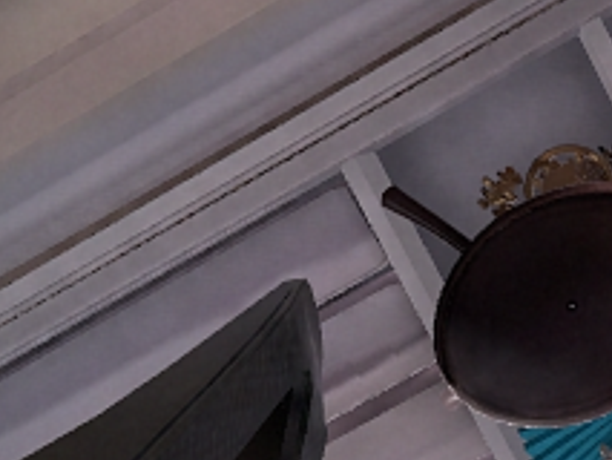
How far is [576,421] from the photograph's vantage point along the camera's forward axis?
4.71 inches

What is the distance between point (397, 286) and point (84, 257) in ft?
0.185

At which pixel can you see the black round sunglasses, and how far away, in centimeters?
(532,263), 11.9 centimeters

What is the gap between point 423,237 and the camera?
0.514 ft

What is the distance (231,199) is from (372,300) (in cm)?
3.3

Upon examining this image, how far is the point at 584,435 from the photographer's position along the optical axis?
139 millimetres

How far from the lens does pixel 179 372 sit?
81 mm

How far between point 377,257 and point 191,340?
4.1cm

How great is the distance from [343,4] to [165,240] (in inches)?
2.32

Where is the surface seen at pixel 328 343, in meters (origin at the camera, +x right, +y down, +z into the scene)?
(0.006, 0.022, 0.150)

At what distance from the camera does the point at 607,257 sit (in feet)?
0.375

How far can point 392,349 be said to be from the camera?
0.480ft

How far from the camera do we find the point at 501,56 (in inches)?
4.85

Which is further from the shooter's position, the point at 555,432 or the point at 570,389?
the point at 555,432

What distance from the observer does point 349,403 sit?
0.498ft

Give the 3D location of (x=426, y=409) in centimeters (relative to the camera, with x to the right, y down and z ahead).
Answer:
(2.4, 3.6, 14.6)
